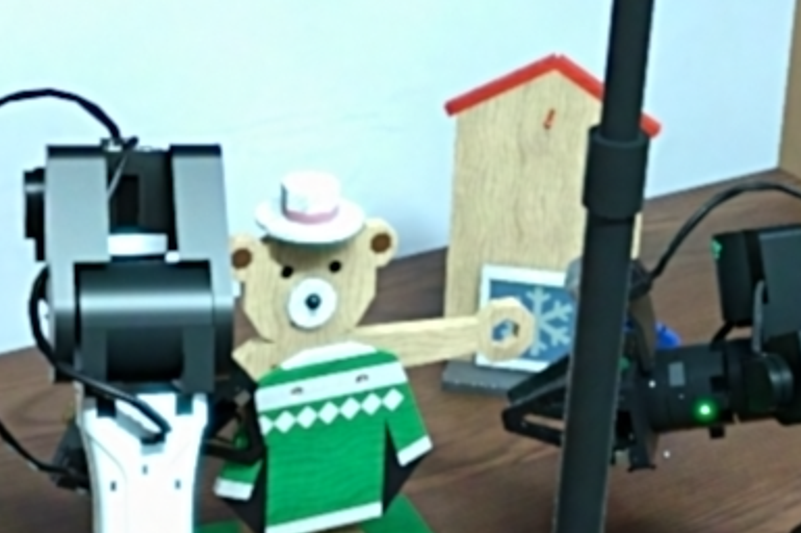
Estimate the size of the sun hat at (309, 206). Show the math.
True size ≈ 6.7 cm
Edge pixels: (257, 206), (357, 206)
Apparent size = 357 - 257 = 100 px
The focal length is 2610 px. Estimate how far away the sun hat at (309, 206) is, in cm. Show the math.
Distance = focal length * true size / apparent size = 2610 * 6.7 / 100 = 174.9 cm
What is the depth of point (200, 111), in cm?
215.4
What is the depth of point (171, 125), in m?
2.141
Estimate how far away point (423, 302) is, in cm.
226.2
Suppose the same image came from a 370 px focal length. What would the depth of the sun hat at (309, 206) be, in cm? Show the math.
Distance = focal length * true size / apparent size = 370 * 6.7 / 100 = 24.8 cm
